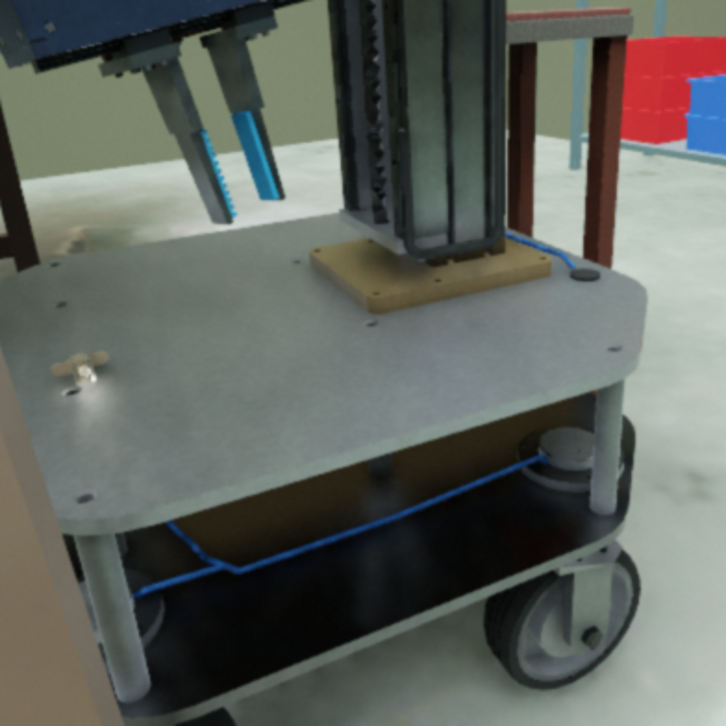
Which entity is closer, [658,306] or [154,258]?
[154,258]

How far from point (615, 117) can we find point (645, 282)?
33.89 inches

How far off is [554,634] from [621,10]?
2.471ft

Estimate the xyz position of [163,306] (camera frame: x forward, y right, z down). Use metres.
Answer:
(0.674, -0.178, -0.052)

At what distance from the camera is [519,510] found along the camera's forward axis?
0.60 m

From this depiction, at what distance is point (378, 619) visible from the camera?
50.8 centimetres

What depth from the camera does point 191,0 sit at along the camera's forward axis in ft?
1.11

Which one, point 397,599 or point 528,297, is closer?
point 397,599

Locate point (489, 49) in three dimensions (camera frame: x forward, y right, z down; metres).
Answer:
(0.617, 0.110, -0.273)

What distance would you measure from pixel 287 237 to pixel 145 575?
42.7 centimetres

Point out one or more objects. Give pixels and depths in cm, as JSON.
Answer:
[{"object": "reddish-brown stool", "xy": [599, 204], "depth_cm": 101.8}]

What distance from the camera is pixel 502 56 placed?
1.842 ft

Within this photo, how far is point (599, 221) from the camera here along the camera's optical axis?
102.7cm

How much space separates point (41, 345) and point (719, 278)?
1607 millimetres

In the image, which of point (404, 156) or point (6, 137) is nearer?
point (404, 156)

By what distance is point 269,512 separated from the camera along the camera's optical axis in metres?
0.62

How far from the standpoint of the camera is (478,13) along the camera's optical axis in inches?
23.57

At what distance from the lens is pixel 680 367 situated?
1.34 meters
